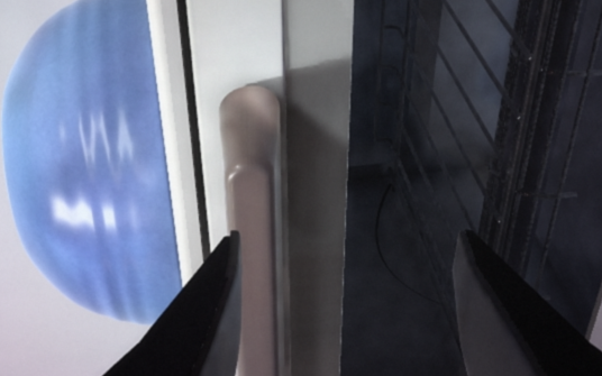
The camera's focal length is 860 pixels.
pixel (x=282, y=106) depth from viewpoint = 0.213 m
estimated 3D distance, pixel (x=228, y=109) to pixel (x=37, y=374) = 0.806 m
direct distance pixel (x=83, y=220)–pixel (x=111, y=264) = 0.018 m
d(pixel (x=282, y=106), pixel (x=522, y=330)) = 0.101 m
viewer distance to pixel (x=256, y=43) = 0.201 m
